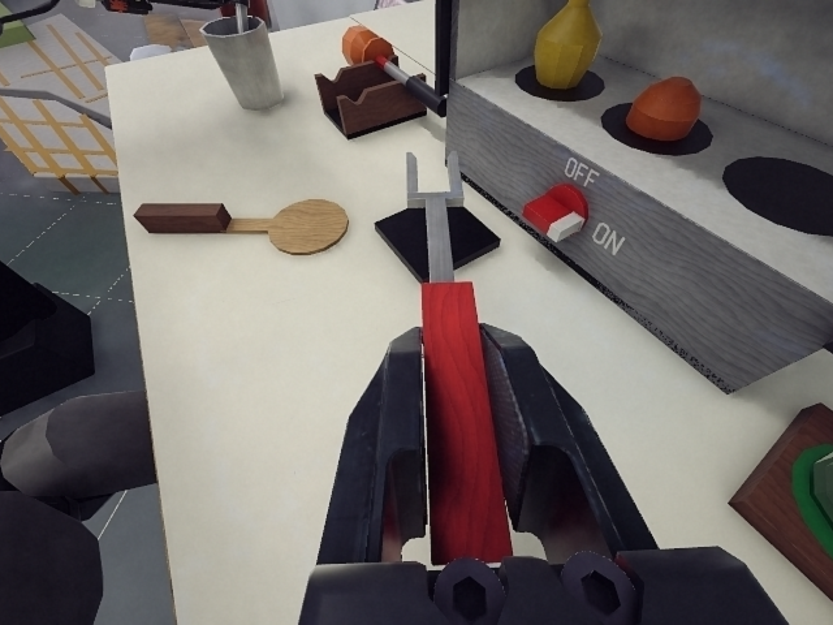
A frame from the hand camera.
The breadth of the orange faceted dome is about 3.8cm.
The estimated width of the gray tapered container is 6.5cm.
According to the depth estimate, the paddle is 29.1cm from the camera.
